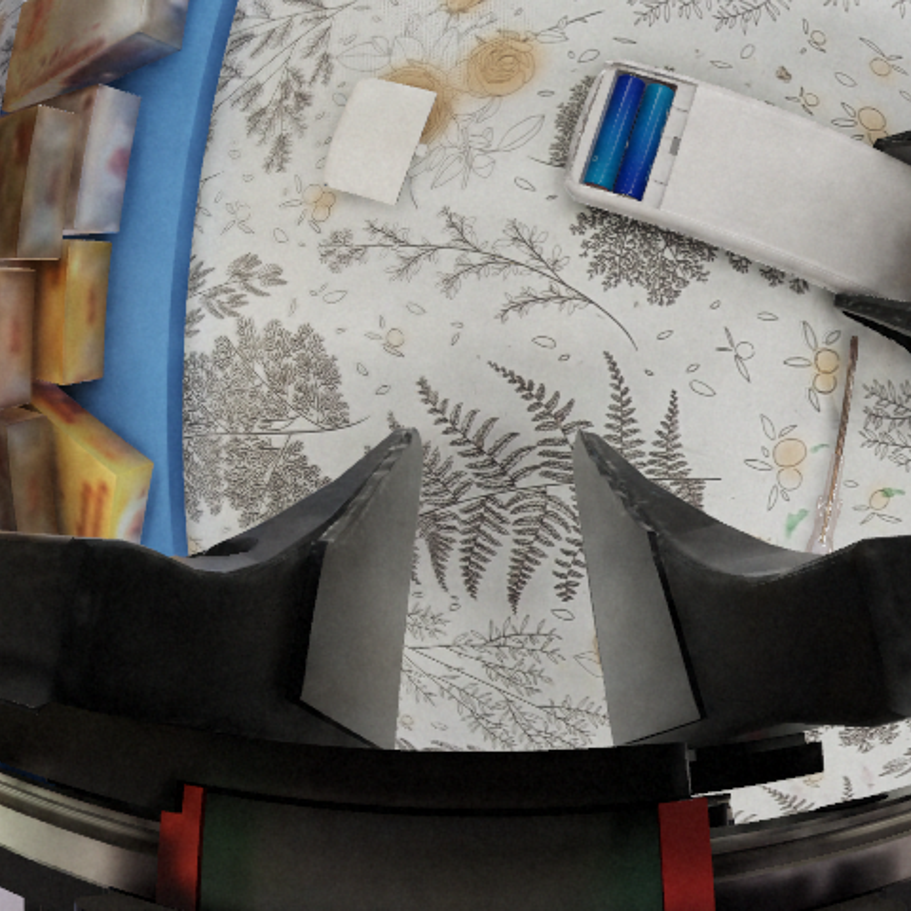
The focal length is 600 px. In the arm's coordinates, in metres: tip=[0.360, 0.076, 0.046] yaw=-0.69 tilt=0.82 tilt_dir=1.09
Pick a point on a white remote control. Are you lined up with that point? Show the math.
White remote control: pixel (794, 196)
Where the gripper would land, going straight down: (549, 384)
Offset right in the picture ≈ 0.085 m
Offset up in the picture ≈ 0.068 m
Picture right, in the arm's axes = (cos(yaw), sin(yaw)) = (cos(-0.69), sin(-0.69)) = (0.771, -0.637)
Picture up, in the arm's axes = (-sin(yaw), cos(yaw)) = (0.637, 0.771)
Move = offset right × picture right + offset up × picture up = 0.085 × (0.771, -0.637) + 0.068 × (0.637, 0.771) = (0.109, -0.002) m
New position = tip + move = (0.360, 0.076) + (0.109, -0.002) = (0.469, 0.074) m
Distance to move = √(0.109² + (-0.002)²) = 0.109 m
Lined up (within 0.02 m)? 0.109 ≥ 0.02, so no
